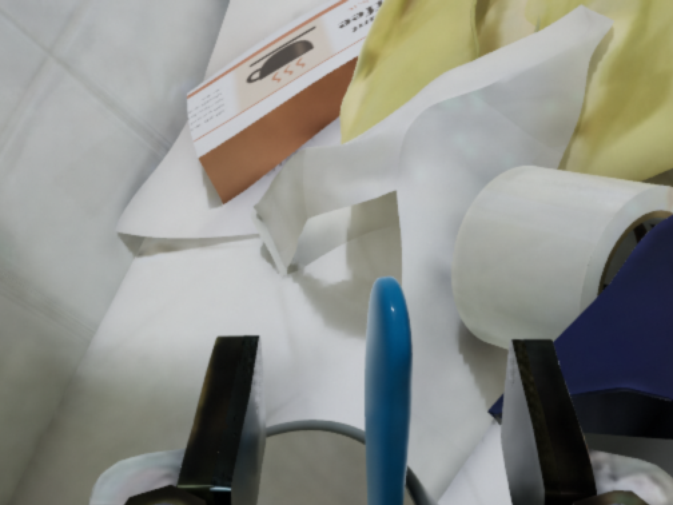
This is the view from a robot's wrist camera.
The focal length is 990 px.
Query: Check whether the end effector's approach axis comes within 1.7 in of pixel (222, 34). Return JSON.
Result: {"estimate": false}
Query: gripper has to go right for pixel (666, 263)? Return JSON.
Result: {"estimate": true}
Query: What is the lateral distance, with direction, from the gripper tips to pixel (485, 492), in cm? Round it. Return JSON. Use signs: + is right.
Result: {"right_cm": 4}
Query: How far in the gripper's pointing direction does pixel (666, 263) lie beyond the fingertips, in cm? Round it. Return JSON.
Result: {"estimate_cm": 8}
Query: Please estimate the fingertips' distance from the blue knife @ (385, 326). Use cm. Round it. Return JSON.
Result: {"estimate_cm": 1}
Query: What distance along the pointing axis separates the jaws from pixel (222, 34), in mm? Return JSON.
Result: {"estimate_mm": 418}
